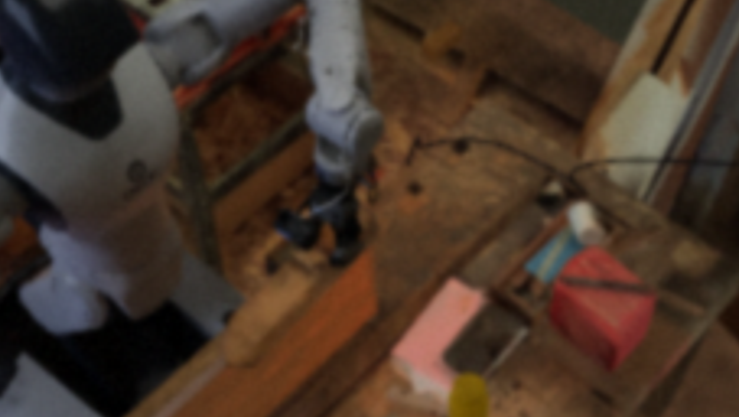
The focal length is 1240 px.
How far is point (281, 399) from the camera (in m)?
2.201
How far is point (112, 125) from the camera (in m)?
1.941
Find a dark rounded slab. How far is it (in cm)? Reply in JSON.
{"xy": [480, 343], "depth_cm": 230.4}
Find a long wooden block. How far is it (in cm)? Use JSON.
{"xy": [281, 301], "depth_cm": 196.0}
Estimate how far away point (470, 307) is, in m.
2.352
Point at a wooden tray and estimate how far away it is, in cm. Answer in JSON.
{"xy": [532, 294], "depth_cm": 237.9}
